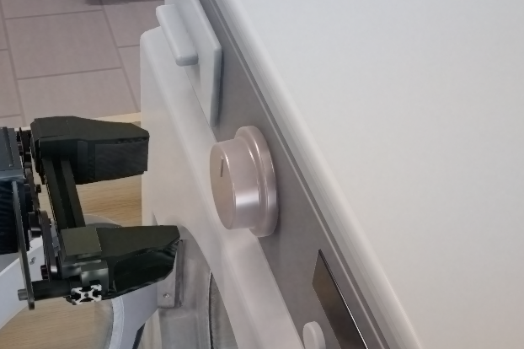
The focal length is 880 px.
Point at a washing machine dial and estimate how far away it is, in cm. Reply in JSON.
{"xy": [248, 172], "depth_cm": 36.8}
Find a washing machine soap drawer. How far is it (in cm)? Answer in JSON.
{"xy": [198, 62], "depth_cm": 44.8}
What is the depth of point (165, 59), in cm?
51.8
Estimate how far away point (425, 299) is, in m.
0.28
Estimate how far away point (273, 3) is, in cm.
39.2
